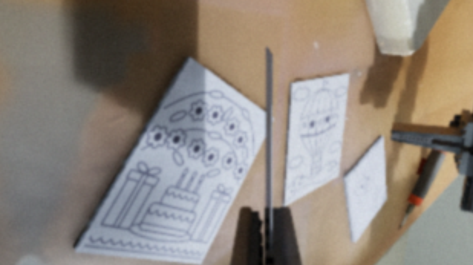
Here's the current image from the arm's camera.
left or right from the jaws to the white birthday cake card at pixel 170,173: left
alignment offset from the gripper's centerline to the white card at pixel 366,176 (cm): 13.6 right, 17.4 down
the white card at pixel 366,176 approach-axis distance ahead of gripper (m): 0.261
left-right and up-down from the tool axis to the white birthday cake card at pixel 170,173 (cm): 5.8 left, 4.4 down
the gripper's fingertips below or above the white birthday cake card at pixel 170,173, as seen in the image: below
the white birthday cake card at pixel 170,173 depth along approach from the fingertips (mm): 91
